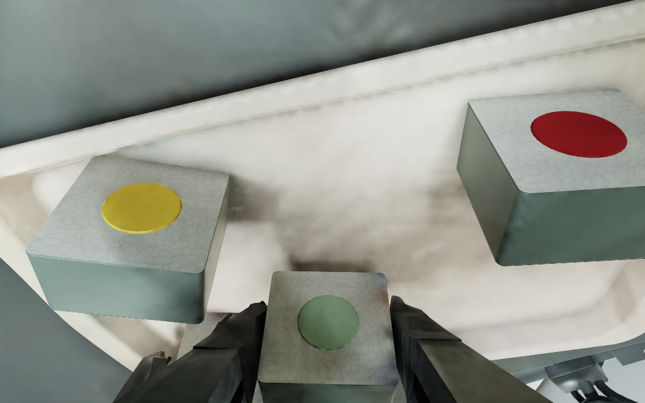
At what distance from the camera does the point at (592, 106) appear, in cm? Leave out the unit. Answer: 9
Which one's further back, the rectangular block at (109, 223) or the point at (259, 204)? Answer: point at (259, 204)
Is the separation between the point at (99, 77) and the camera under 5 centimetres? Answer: no
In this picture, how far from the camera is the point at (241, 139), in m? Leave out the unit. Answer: 0.11
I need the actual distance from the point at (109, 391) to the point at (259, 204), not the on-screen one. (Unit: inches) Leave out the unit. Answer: 7
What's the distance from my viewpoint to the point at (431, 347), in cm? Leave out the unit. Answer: 10
